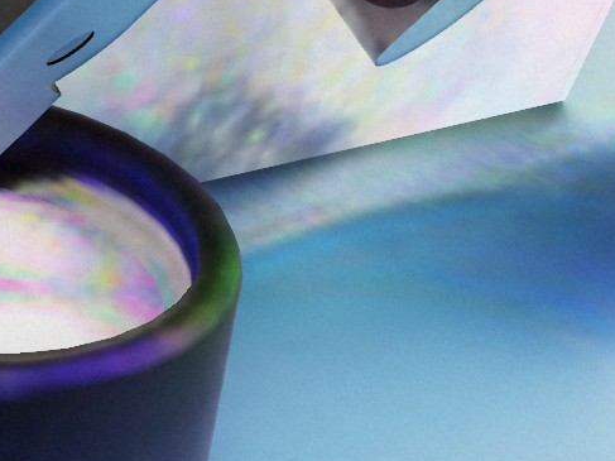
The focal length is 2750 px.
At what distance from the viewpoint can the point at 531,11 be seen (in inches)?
18.86

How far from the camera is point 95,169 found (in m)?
0.371

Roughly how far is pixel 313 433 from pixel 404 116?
3.91 inches

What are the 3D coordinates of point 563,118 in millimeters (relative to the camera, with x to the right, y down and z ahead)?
(46, -20, 499)

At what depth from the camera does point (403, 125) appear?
1.564 ft

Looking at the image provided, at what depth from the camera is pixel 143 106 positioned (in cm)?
42.9

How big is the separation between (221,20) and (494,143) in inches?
2.91

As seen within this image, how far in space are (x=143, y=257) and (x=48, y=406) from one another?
0.051 m

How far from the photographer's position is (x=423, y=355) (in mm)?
415

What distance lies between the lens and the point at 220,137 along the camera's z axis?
0.446 metres

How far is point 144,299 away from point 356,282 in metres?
0.082

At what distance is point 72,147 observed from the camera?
0.372 metres

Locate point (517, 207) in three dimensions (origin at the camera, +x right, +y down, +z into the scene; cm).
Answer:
(3.5, -0.4, 46.4)

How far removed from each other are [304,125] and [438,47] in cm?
2.8

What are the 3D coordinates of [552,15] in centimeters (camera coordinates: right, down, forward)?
(4.3, -3.8, 48.4)

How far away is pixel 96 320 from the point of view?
34.8cm

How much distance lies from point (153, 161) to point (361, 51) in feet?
0.315

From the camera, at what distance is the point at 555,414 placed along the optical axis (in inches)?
16.00
